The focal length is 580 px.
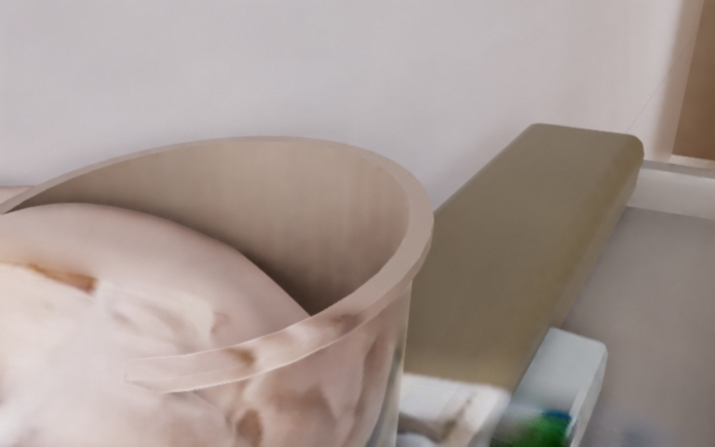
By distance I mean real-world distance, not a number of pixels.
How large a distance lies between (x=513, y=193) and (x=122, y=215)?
0.29 m

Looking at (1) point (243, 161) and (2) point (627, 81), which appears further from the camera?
(2) point (627, 81)

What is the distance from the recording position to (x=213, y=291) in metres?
0.18

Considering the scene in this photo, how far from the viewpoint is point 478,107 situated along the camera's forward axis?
0.63m

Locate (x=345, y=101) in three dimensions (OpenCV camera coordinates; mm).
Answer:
(-8, -87, 416)

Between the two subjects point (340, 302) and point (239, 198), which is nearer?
point (340, 302)

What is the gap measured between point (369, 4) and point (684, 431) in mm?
331

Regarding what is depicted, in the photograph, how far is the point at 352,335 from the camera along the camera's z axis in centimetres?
14.7

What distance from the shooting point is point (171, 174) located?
24.5 centimetres

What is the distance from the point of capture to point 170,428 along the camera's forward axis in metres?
0.12

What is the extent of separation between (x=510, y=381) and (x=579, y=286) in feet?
0.44

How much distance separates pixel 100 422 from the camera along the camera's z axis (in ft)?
0.36

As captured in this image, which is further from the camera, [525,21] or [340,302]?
[525,21]

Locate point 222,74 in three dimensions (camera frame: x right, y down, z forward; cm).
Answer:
(-7.3, -8.1, 31.4)

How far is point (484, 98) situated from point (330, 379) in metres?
0.54

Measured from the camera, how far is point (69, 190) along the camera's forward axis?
0.722 feet

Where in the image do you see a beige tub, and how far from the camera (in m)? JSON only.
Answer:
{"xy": [347, 258], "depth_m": 0.247}

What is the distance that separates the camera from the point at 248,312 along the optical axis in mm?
190
